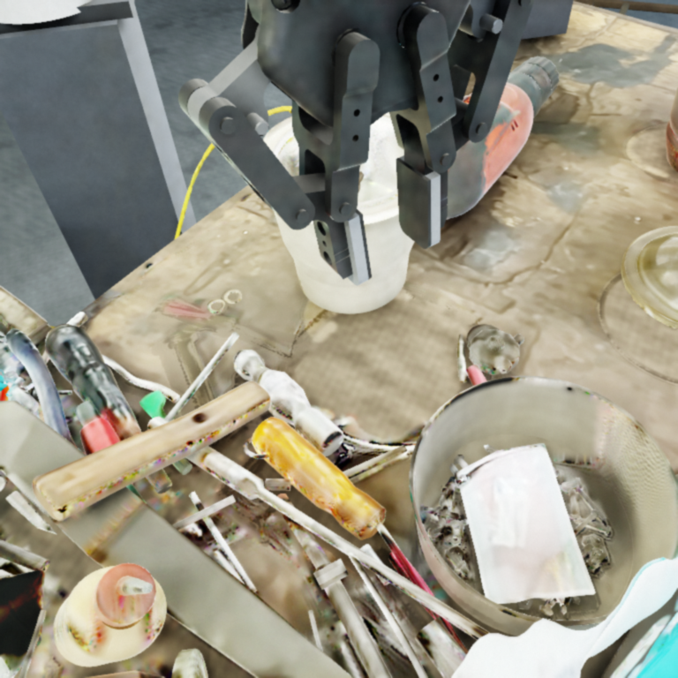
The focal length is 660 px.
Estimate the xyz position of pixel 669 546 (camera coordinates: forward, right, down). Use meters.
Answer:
(0.327, 0.163, 0.102)

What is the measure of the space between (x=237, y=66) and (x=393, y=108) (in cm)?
5.9

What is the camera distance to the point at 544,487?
0.384 meters

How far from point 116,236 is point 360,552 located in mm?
613

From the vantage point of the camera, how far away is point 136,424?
0.416 m

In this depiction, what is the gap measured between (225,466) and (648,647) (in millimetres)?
229

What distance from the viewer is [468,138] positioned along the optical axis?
0.870 ft

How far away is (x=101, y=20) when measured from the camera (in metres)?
0.637

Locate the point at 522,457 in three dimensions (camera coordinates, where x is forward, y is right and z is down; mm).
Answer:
(398, 110, 71)

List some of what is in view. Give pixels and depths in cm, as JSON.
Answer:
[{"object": "orange handled screwdriver", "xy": [340, 490], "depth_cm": 37.3}, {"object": "small packet", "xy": [523, 531], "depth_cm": 37.0}, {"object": "long thin metal rod", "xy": [229, 471], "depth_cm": 37.8}]

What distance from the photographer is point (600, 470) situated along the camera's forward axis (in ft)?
1.303

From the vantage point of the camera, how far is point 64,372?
43.3 cm

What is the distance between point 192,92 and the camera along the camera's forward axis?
21.0 centimetres

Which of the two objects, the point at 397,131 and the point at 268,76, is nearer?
the point at 268,76

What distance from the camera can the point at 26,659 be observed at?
32.2 centimetres

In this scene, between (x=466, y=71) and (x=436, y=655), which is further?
(x=436, y=655)

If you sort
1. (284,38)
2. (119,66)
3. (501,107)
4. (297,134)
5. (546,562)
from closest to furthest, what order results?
1. (284,38)
2. (297,134)
3. (546,562)
4. (501,107)
5. (119,66)

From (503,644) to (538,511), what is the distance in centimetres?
11.1
